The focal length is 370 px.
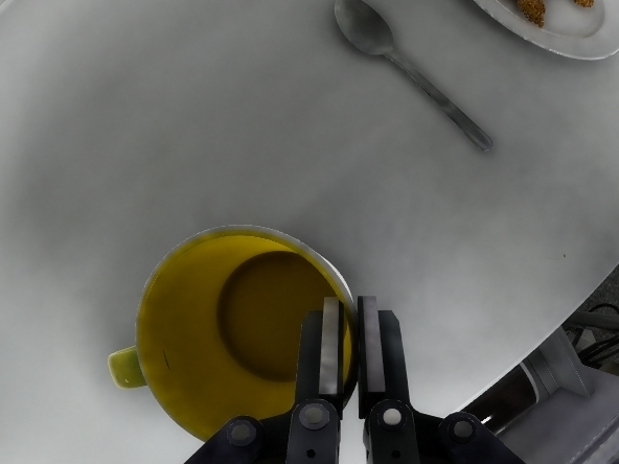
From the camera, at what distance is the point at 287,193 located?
0.23 m

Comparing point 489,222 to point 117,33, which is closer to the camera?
point 489,222

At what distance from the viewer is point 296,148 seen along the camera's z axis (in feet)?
0.77

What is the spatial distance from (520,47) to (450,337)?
223 mm

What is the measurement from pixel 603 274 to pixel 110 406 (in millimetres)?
370

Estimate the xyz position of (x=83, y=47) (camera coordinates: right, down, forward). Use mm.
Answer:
(-201, -158, 259)

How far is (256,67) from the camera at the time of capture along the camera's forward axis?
9.57 inches

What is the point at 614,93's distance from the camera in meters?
0.22

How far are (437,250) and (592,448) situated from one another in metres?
0.30

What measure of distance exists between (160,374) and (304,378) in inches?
2.47

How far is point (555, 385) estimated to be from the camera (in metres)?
0.38

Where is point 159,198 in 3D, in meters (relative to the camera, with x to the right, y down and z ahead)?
(-0.101, -0.022, 0.238)

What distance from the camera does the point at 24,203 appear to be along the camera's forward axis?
247 millimetres

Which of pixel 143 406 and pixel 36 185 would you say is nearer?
pixel 143 406

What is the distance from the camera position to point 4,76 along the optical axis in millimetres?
265

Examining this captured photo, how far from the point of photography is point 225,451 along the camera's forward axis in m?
0.08

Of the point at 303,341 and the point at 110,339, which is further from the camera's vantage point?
the point at 110,339
